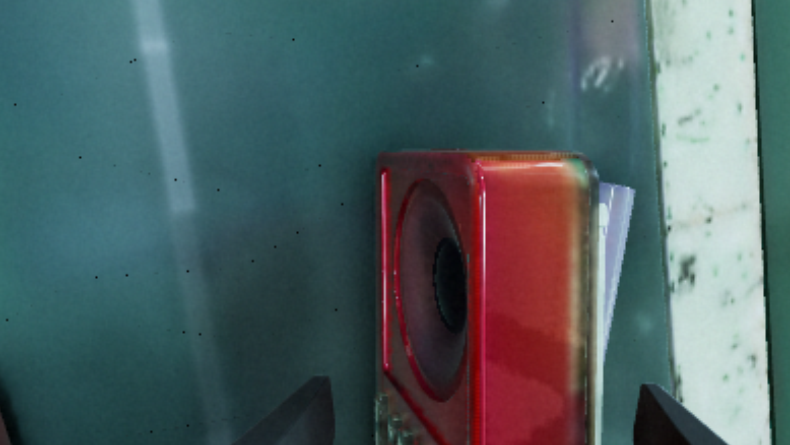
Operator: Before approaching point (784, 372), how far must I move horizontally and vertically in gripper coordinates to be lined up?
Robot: right 130 mm; down 92 mm
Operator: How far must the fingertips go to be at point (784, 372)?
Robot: 195 mm
